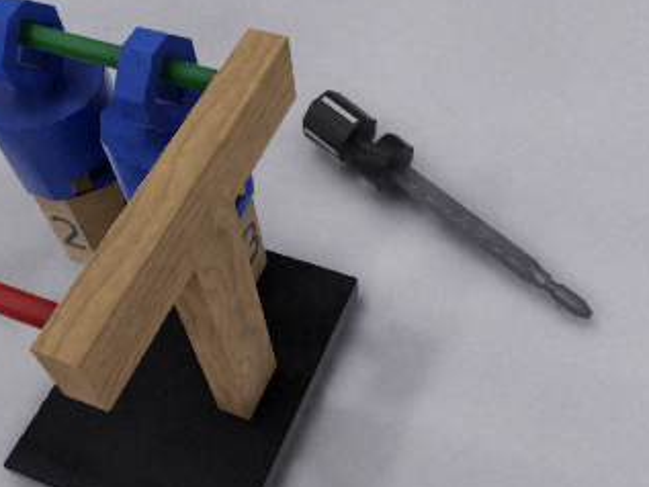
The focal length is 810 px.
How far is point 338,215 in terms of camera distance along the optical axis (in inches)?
15.51

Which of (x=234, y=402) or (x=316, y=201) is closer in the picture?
(x=234, y=402)

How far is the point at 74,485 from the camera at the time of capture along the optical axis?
0.31 m

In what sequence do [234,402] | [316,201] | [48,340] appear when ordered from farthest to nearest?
[316,201]
[234,402]
[48,340]

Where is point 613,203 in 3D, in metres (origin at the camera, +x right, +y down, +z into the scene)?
(0.138, -0.019, 0.387)

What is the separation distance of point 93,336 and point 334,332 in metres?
0.17

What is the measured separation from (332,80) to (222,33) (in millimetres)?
79

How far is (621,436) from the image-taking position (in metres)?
0.32

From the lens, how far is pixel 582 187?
1.292ft

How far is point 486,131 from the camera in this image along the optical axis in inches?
16.48

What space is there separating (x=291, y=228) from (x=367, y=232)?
3.7 cm

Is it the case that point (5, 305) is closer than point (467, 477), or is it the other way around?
point (5, 305)

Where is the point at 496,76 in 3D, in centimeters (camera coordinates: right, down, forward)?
(9.4, -9.1, 44.1)

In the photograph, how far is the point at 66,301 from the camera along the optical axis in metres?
0.20

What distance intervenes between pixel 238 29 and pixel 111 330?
31.7cm

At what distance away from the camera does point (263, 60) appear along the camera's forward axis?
0.24 m

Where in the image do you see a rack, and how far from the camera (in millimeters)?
(224, 397), 314 millimeters

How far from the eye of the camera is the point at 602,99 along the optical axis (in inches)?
16.78
